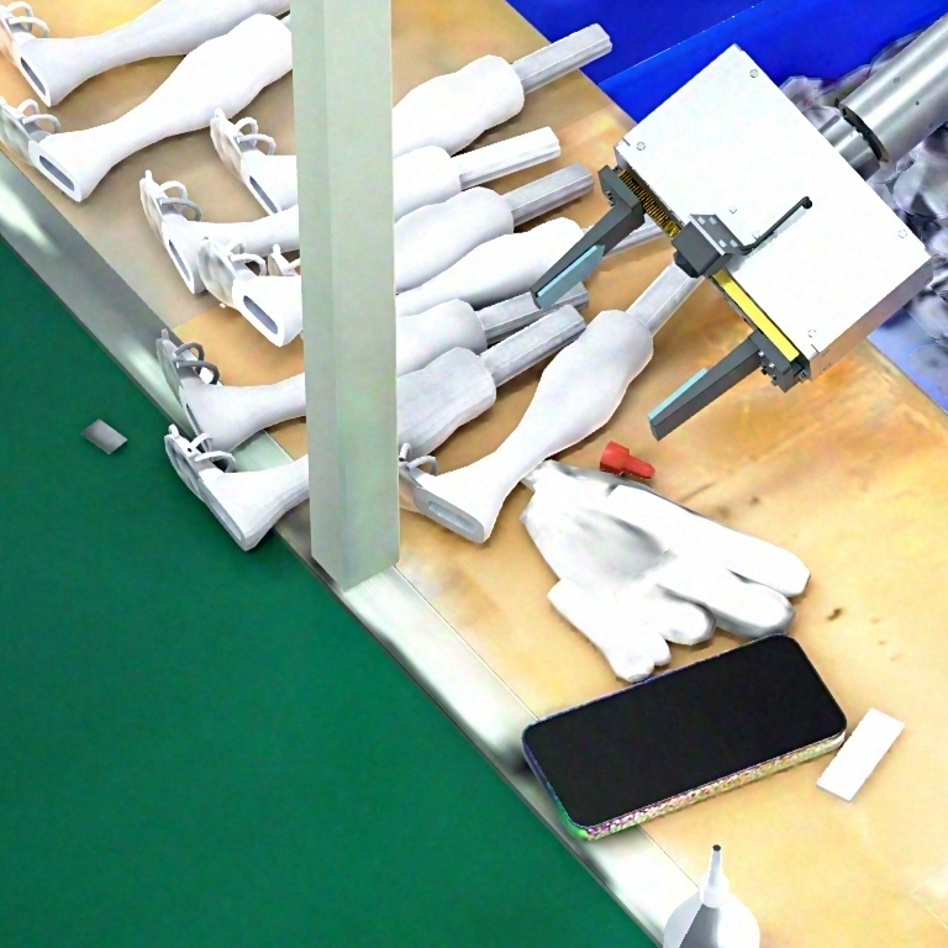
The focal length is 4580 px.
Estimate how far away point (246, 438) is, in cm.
246.0
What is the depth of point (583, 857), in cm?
229.6
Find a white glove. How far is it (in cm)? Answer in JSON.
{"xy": [611, 554], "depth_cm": 240.5}
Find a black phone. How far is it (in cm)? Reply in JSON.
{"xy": [635, 769], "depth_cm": 231.8}
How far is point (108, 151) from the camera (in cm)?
257.8
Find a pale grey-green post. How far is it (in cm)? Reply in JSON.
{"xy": [349, 70], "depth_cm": 212.4}
